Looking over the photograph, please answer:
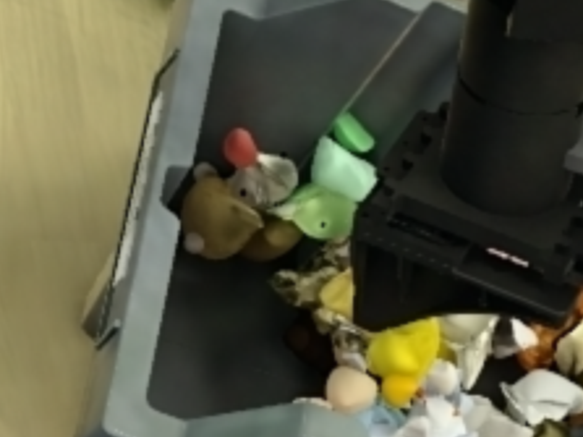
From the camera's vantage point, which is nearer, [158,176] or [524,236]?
[524,236]

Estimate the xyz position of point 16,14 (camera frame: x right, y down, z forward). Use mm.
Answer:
(-147, -109, 1280)

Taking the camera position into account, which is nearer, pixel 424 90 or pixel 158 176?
pixel 158 176

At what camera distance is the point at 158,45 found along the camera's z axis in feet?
4.309

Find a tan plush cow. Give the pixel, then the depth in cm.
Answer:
(581, 349), 124.9 cm

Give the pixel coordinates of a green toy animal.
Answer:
[333,215]

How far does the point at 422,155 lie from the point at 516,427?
22.7cm

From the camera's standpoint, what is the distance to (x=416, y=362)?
3.572 feet

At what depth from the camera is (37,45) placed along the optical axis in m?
1.275

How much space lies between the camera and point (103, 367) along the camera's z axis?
3.478ft

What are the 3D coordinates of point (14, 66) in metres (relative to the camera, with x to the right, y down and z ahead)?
(-0.146, -0.080, 1.261)

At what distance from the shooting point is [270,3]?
118.9 centimetres

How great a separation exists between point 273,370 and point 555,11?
357 millimetres

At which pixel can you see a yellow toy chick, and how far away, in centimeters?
(406, 354), 108.7 centimeters

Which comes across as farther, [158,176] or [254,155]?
[254,155]

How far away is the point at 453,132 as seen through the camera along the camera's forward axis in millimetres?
1012

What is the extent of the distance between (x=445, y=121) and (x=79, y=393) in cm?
24.4

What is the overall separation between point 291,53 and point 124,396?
0.236 metres

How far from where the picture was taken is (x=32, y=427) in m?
1.156

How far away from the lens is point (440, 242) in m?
1.029
